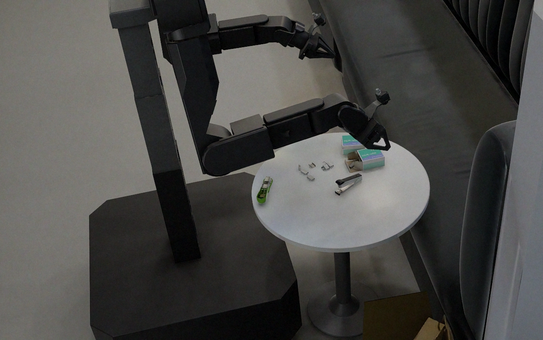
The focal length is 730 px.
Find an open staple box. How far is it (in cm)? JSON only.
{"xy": [370, 157], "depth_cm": 206.0}
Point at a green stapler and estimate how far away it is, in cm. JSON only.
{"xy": [265, 189], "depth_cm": 202.2}
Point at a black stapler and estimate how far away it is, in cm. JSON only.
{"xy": [345, 183], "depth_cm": 199.4}
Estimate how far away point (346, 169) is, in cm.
208.1
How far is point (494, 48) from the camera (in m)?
2.538
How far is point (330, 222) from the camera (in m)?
1.917
